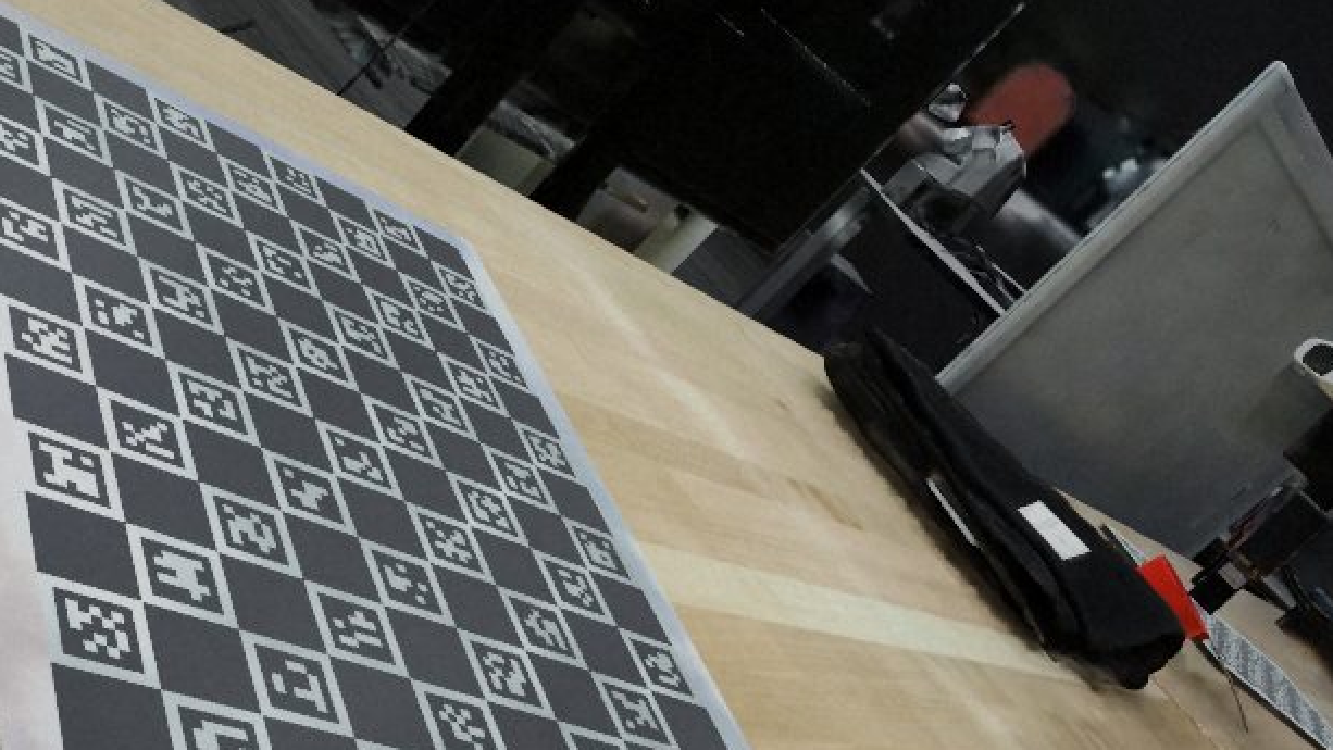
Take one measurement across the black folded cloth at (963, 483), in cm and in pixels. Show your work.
Physical size: about 27.6 cm
Edges: (830, 350), (1154, 673)
Size in the image = sqrt((1154 - 830)^2 + (673 - 350)^2) = 457 px
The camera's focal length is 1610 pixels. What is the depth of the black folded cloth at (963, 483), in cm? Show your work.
Depth = focal length * physical size / size in the image = 1610 * 27.6 / 457 = 97.2 cm
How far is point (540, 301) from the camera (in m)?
0.667
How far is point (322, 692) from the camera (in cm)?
28.9
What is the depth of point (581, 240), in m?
0.815
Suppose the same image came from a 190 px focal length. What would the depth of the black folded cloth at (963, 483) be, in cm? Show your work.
Depth = focal length * physical size / size in the image = 190 * 27.6 / 457 = 11.5 cm
